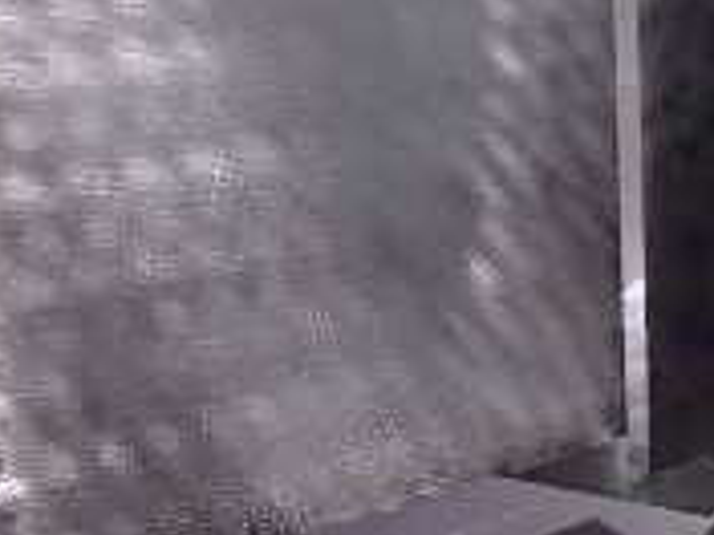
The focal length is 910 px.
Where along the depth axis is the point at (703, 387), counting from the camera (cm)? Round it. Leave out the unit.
29
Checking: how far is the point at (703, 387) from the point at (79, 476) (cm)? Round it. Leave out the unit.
19
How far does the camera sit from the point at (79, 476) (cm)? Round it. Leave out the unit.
19
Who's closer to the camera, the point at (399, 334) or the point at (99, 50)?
point at (99, 50)
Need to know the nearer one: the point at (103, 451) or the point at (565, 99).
point at (103, 451)
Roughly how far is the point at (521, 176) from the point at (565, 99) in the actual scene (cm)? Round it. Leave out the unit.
2
